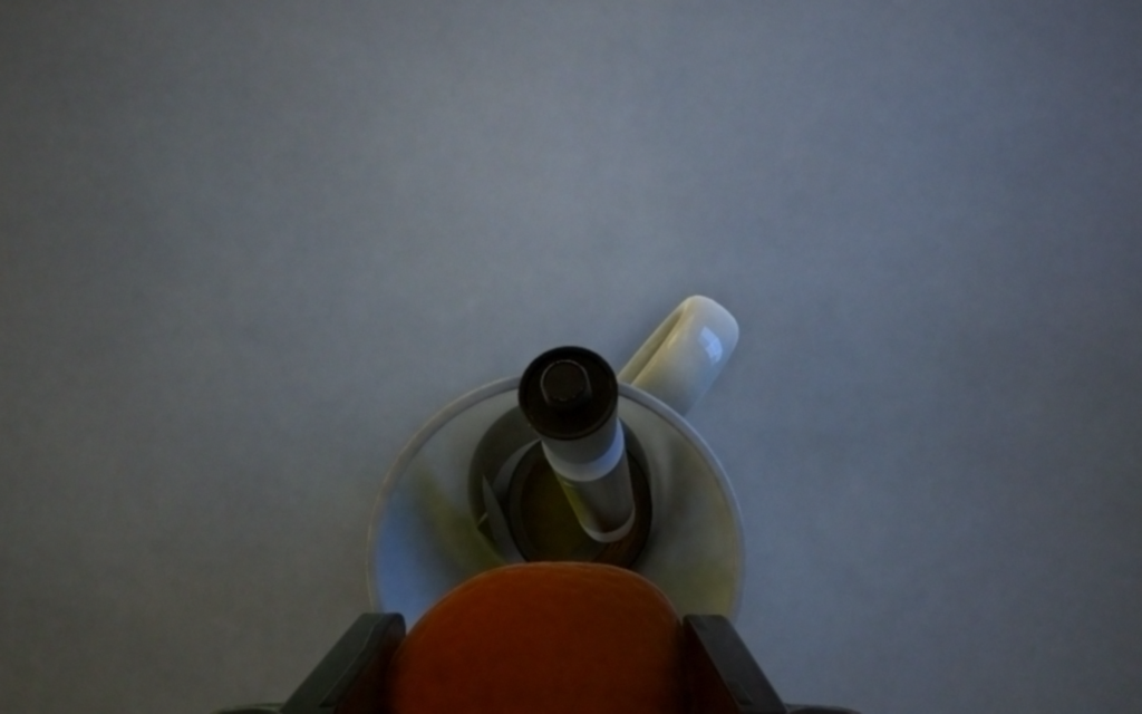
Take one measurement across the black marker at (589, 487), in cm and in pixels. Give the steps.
Real size ~ 1.6 cm
Opposite edges: (566, 495), (629, 474)
Size in pixels = sqrt((629 - 566)**2 + (495 - 474)**2) = 66 px
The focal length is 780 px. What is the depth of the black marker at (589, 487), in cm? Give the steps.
Depth = focal length * real size / size in pixels = 780 * 1.6 / 66 = 18.9 cm
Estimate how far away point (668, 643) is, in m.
0.109
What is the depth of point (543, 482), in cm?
25.3
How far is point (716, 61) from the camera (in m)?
0.275
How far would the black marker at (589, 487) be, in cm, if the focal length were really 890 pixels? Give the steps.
Depth = focal length * real size / size in pixels = 890 * 1.6 / 66 = 21.6 cm
